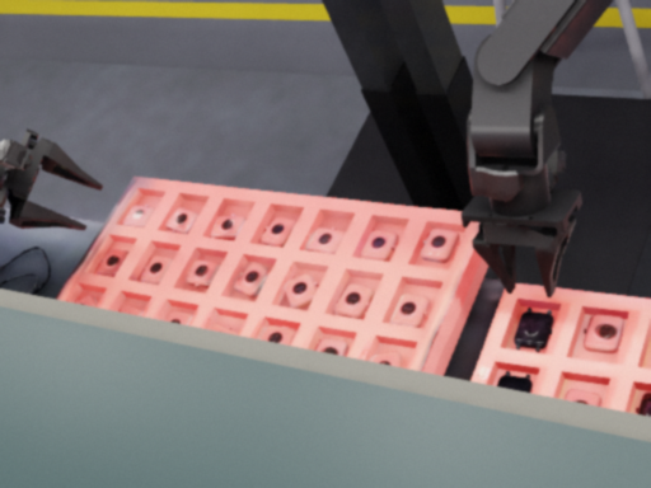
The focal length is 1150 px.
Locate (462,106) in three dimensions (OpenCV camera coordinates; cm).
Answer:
(20.5, -20.7, 172.5)

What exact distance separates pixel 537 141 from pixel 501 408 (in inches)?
18.80

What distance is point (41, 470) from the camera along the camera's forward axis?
0.70 metres

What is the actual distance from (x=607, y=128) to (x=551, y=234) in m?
0.98

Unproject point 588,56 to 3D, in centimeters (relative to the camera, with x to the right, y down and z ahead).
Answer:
(57.2, -40.9, 250.1)

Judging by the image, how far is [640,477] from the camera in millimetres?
560

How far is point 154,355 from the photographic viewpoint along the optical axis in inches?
28.54

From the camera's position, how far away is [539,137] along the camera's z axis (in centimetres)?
103.6

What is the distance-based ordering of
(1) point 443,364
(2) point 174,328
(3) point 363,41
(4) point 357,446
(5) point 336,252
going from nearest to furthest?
(4) point 357,446 → (2) point 174,328 → (1) point 443,364 → (5) point 336,252 → (3) point 363,41

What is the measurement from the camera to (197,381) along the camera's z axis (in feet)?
2.29

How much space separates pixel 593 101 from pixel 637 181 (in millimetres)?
215

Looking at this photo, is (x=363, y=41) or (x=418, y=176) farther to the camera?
(x=418, y=176)

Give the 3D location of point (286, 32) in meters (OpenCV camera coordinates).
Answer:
(-0.099, -0.543, 2.942)

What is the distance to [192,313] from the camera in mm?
1326

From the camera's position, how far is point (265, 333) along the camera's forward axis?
125.6 centimetres

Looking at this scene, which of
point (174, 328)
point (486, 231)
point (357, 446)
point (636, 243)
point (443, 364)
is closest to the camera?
point (357, 446)

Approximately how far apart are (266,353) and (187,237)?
713 mm

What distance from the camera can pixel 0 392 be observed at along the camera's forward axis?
2.470ft

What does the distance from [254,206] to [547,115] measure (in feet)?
1.48

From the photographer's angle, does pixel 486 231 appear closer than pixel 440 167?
Yes

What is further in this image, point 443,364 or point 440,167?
point 440,167

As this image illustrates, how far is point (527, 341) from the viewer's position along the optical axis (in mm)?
1159

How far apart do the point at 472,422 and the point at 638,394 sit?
525mm
